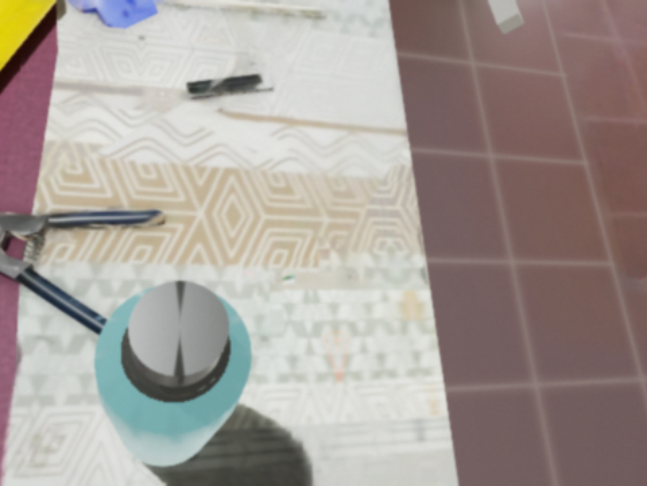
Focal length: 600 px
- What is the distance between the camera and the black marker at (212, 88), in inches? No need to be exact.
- 27 inches.
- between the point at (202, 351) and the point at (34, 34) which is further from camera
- The point at (34, 34).
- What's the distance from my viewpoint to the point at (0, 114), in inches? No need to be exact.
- 25 inches.
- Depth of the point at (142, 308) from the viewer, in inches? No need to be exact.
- 10 inches.
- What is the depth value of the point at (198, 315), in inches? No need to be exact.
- 11 inches.
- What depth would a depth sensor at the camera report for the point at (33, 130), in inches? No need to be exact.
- 25 inches.
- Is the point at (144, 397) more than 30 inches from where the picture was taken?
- No.
